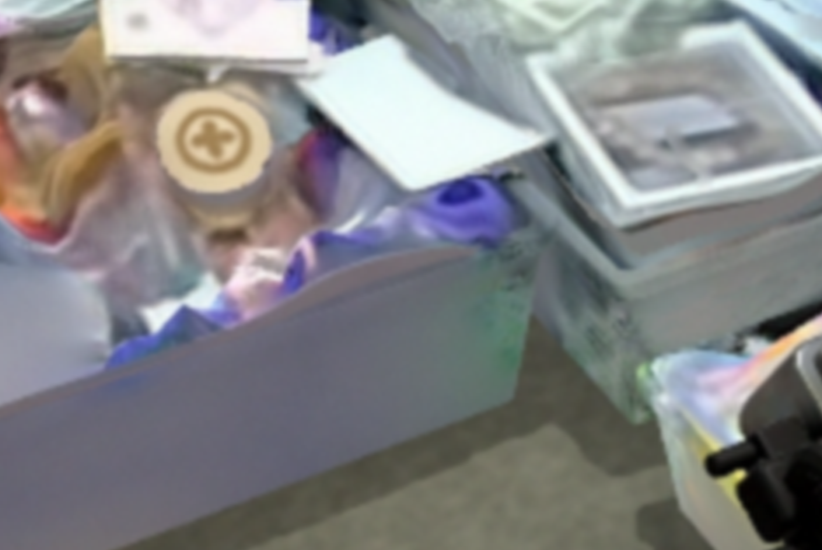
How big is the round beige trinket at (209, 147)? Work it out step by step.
Physical span ≈ 4.1 cm
Edge pixels: (157, 147), (272, 147)
Span in the image = 272 − 157 = 115 px
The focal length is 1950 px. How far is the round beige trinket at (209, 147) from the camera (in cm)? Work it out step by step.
Depth = focal length × physical span ÷ span in the image = 1950 × 4.1 ÷ 115 = 69.5 cm
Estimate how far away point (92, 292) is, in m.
0.691
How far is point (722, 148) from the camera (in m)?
0.683
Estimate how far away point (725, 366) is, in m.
0.613
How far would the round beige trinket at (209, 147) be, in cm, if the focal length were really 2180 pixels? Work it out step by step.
Depth = focal length × physical span ÷ span in the image = 2180 × 4.1 ÷ 115 = 77.7 cm
